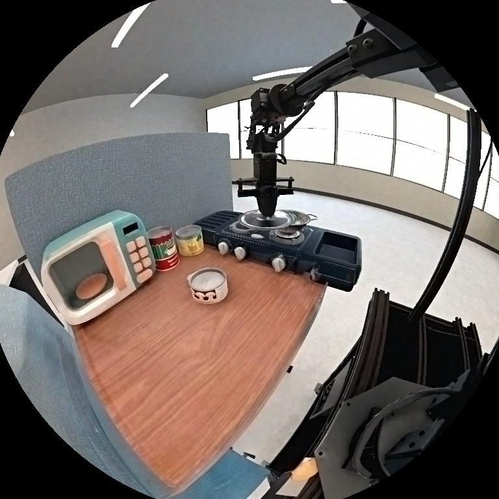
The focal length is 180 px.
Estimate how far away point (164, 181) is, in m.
0.422
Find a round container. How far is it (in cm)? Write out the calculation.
Pixel: (203, 281)
Endpoints: (191, 291), (226, 280)
Size in the image = √((226 - 191)² + (291 - 280)²) = 37 px
True size ≈ 6.2 cm
Distance = focal length × true size / size in the image = 180 × 6.2 / 37 = 30.2 cm
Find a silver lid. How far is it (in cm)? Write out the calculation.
Pixel: (255, 219)
Endpoints: (238, 219), (294, 219)
Size in the image = 294 - 238 = 56 px
True size ≈ 9.9 cm
Distance = focal length × true size / size in the image = 180 × 9.9 / 56 = 31.8 cm
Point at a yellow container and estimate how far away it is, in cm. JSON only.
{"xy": [195, 245], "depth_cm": 42.6}
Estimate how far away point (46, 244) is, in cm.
20.1
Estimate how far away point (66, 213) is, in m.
0.231
